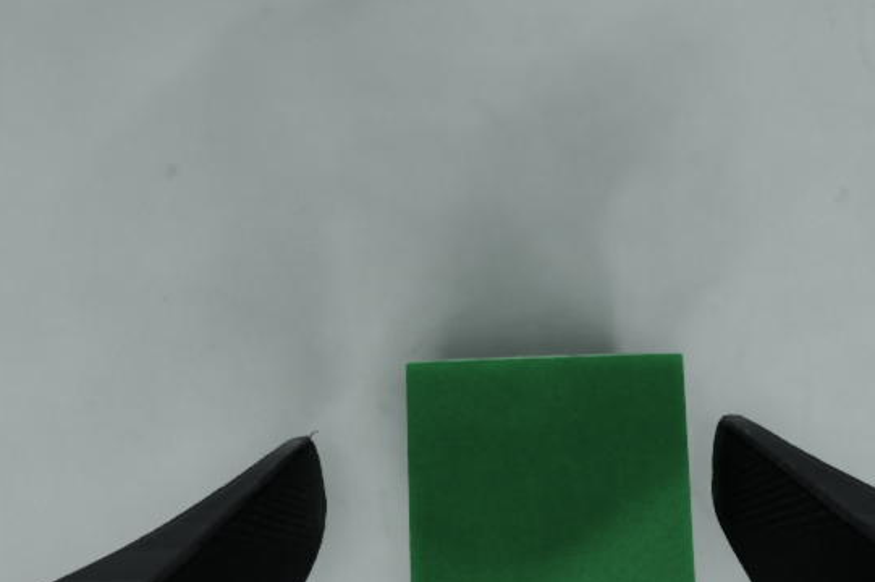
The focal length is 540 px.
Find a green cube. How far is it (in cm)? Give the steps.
Location: (505, 555)
Edge pixels: (409, 507), (690, 492)
Size in pixels = sqrt((690 - 409)**2 + (507 - 492)**2) = 281 px
Real size ~ 5.0 cm
Depth = focal length * real size / size in pixels = 540 * 5.0 / 281 = 9.6 cm
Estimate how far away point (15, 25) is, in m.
0.15
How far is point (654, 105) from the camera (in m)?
0.15
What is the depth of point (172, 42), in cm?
14.8
